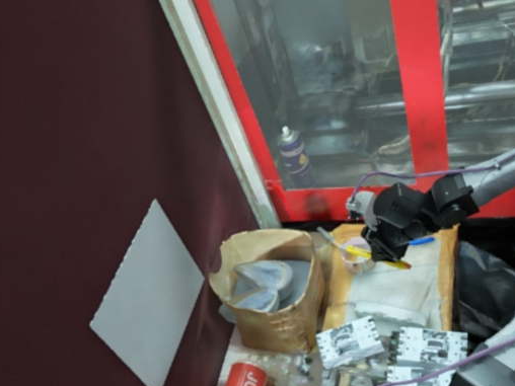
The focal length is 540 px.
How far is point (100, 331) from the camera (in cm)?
92.4
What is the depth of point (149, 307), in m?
1.06
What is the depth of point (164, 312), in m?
1.11
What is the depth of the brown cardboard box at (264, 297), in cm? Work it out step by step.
Physical span ≈ 29.8 cm
Edges: (256, 349), (275, 228)
Span in the image = √((275 − 256)² + (349 − 228)²) = 122 px
Distance = focal length × physical span / span in the image = 540 × 29.8 / 122 = 131.9 cm
